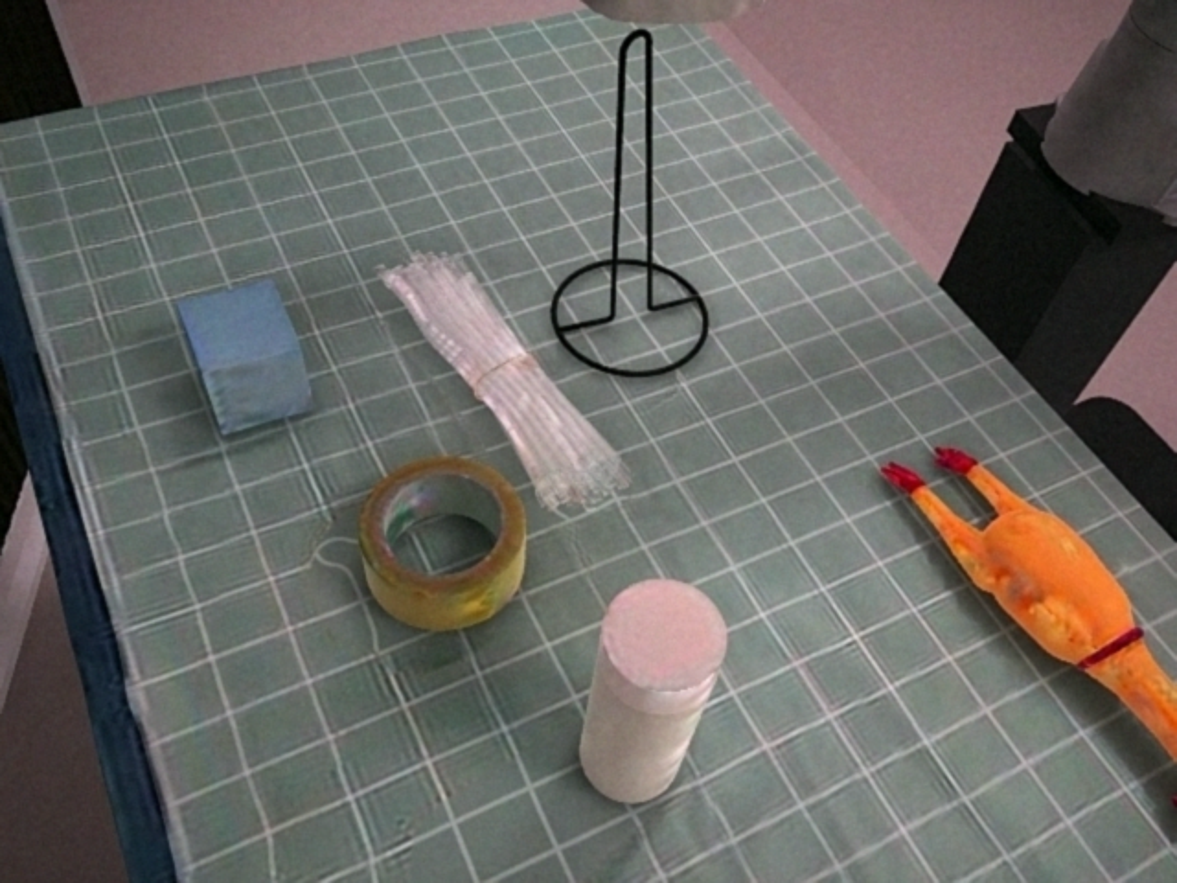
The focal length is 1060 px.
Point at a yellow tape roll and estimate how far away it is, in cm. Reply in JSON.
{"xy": [420, 501], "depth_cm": 70.7}
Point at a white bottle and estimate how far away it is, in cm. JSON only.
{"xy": [637, 740], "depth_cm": 53.8}
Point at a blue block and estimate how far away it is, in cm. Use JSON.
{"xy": [256, 379], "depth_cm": 72.4}
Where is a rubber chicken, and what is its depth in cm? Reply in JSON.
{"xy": [1028, 560], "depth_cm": 67.8}
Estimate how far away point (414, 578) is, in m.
0.643
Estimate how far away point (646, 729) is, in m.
0.524
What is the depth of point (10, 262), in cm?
83.8
